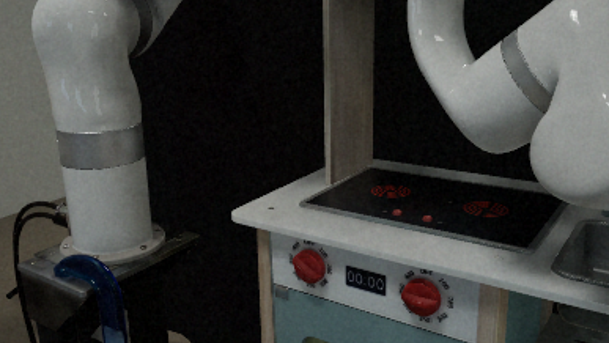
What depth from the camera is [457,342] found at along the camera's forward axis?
0.602m

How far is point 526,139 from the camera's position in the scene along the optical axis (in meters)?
0.456

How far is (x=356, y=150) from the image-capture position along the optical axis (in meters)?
0.846

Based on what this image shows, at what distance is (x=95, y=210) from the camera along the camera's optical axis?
26.35 inches

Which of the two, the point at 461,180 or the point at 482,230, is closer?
the point at 482,230

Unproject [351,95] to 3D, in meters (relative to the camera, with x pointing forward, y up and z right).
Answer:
(0.812, 0.103, 0.064)

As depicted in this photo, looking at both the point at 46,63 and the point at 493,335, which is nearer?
the point at 493,335

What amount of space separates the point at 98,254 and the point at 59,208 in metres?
0.115

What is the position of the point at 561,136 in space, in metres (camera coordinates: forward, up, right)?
(0.397, 0.023, 0.168)

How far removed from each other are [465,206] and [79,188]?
44.0cm

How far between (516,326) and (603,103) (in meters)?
0.376

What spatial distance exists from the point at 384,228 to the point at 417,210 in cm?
6.4

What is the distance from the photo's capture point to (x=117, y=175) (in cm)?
66.6

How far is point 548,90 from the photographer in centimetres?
41.6

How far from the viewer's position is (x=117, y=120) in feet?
2.137

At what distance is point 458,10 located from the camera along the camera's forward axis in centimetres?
50.6

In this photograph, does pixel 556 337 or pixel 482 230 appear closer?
pixel 482 230
